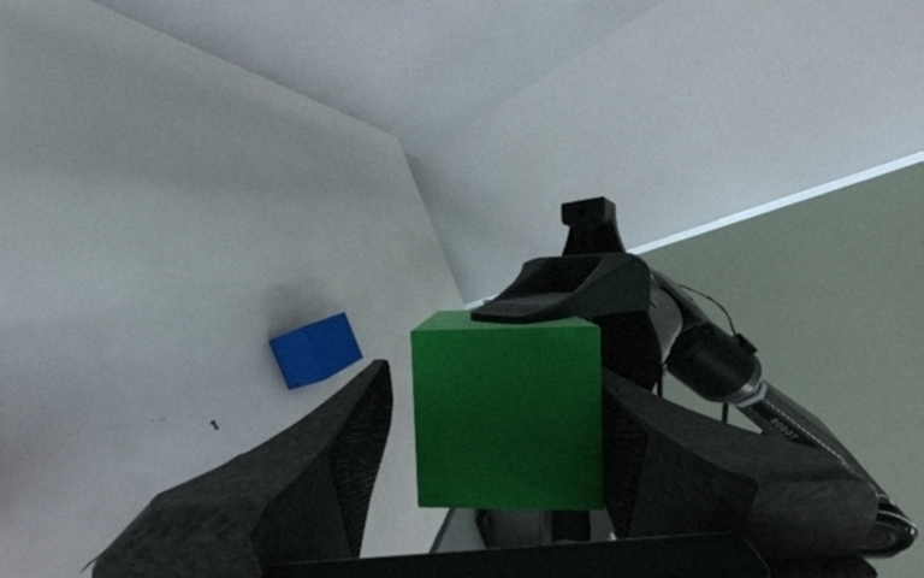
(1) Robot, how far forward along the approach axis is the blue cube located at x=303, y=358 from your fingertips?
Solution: 133 millimeters
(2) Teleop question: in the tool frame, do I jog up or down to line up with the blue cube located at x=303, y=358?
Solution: Down
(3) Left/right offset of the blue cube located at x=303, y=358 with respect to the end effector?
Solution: Left 134 millimeters
